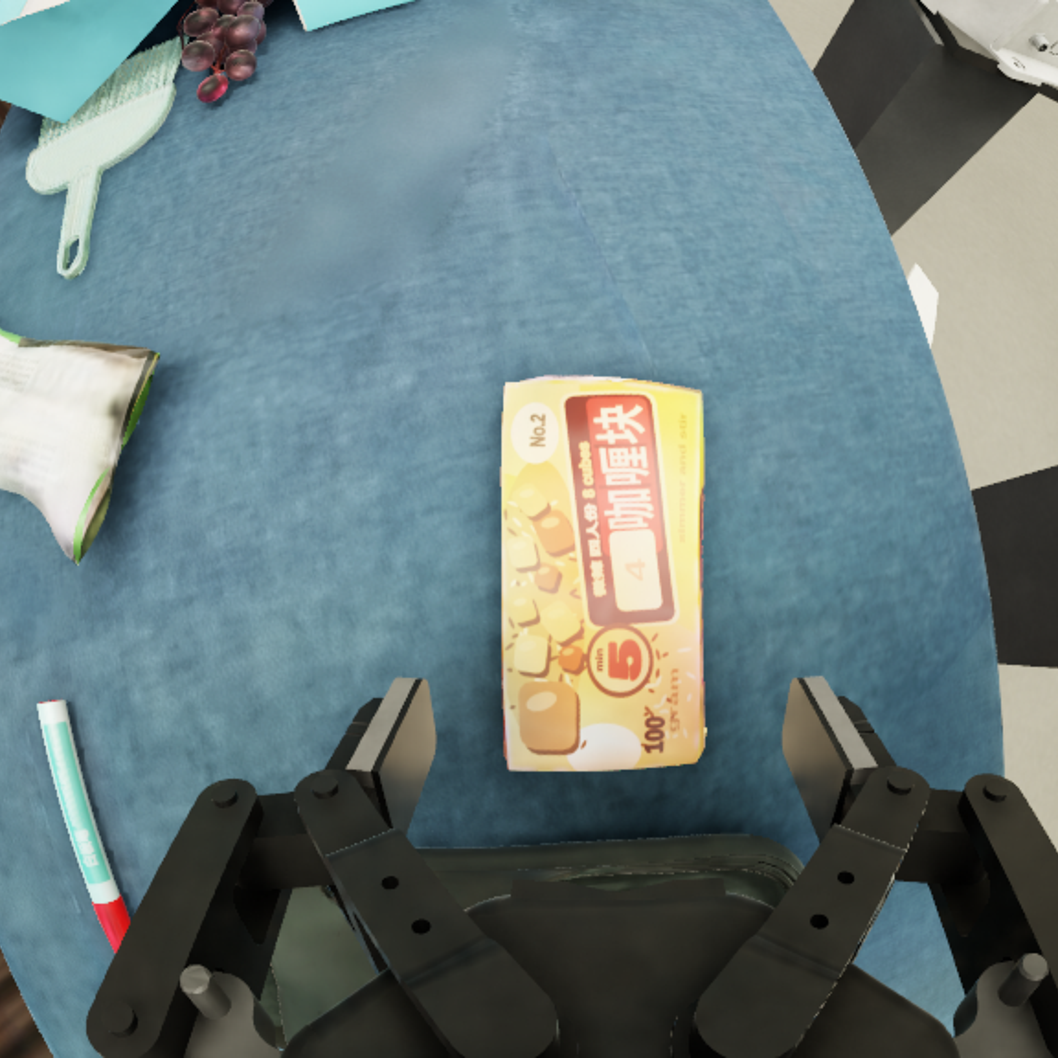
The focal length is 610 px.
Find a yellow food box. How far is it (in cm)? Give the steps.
Location: (594, 537)
Endpoints: (600, 376), (605, 771)
Size in pixels = √((605 − 600)² + (771 − 376)²) = 395 px
Real size ≈ 15.4 cm
Distance = focal length × real size / size in pixels = 610 × 15.4 / 395 = 23.8 cm
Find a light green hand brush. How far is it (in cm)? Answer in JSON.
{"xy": [72, 158], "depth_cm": 22.7}
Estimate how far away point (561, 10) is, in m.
0.288
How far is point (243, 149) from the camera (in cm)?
25.0
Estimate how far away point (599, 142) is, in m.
0.275
